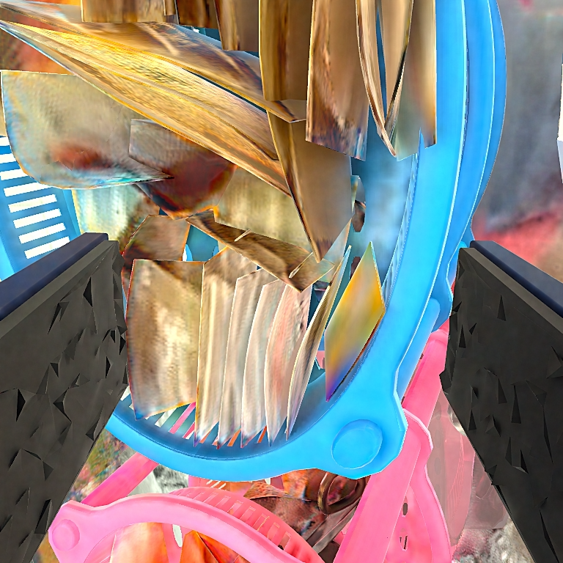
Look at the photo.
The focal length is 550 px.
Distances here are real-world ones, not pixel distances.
* **point-to-point distance pixel [97, 457]–pixel [433, 369]:** 162.5 cm.
* **point-to-point distance pixel [64, 98]–pixel [394, 109]:** 11.9 cm.
* **point-to-point distance pixel [146, 268]–pixel [530, 336]:** 18.3 cm.
